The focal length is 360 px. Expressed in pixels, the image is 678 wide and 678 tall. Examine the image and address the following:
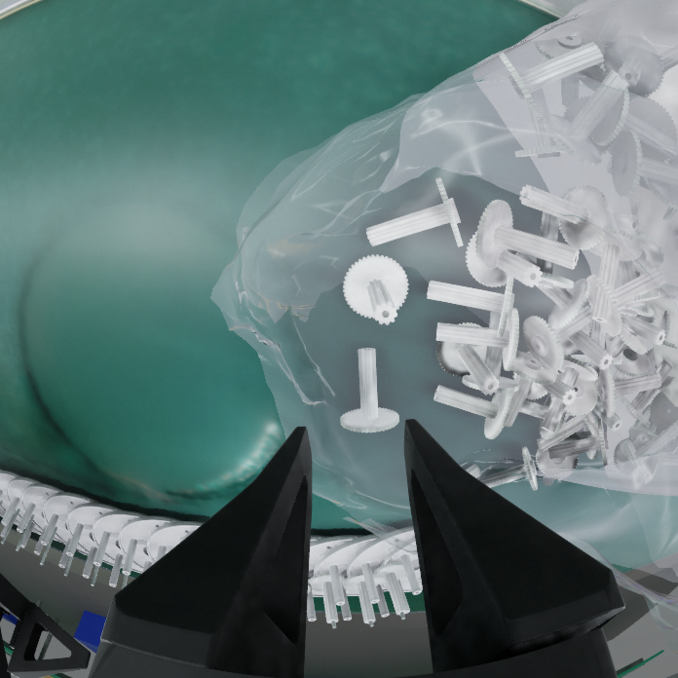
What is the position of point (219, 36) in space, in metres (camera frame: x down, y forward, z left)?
(-0.095, 0.082, 0.037)

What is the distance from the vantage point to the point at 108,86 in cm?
8.5

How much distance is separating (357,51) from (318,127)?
0.03 meters

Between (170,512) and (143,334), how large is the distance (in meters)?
0.10

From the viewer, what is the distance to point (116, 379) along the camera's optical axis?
0.13m

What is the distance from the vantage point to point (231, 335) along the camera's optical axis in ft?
0.41

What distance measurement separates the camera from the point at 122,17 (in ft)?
0.24

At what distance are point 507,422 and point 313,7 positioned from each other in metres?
0.16

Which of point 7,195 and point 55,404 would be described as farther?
point 55,404

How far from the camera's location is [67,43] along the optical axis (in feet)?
0.24

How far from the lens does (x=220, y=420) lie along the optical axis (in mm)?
138

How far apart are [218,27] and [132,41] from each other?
3.2cm

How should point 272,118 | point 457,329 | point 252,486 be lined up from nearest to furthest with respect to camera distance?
point 252,486 → point 272,118 → point 457,329

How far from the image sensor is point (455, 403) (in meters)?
0.13

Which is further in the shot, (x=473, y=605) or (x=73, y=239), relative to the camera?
(x=73, y=239)

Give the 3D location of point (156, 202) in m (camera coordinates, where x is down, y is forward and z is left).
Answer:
(-0.045, 0.104, 0.060)

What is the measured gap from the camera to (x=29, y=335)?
4.79 inches

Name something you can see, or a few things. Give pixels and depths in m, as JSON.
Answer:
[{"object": "white disc", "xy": [34, 496], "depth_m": 0.155}, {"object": "white gear", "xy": [376, 421], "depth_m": 0.122}]
